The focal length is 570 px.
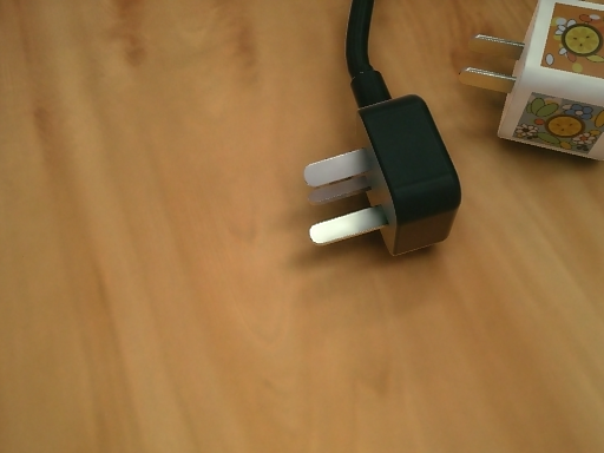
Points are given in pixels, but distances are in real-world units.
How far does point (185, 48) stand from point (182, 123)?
0.104ft

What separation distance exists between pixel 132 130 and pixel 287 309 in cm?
8.4

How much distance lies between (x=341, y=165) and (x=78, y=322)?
0.091 metres

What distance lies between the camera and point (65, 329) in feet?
0.556

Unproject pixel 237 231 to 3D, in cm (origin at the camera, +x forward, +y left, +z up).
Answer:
(17.6, 2.0, -0.2)

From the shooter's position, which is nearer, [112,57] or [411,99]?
[411,99]

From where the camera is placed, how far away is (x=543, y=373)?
5.96 inches

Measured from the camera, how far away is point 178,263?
0.571 ft

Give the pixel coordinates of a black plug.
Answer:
(405, 133)

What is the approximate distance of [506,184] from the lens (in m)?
0.174

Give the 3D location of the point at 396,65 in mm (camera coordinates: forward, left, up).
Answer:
(195, -32, 55)

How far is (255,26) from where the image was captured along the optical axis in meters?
0.208

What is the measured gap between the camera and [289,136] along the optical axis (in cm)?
18.8

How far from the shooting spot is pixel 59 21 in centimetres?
21.8

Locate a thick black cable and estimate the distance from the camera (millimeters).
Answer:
[358,7], 173 millimeters

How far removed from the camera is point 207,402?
0.157 m

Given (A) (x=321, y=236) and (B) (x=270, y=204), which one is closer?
(A) (x=321, y=236)

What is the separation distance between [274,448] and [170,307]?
50mm

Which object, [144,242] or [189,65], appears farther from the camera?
[189,65]
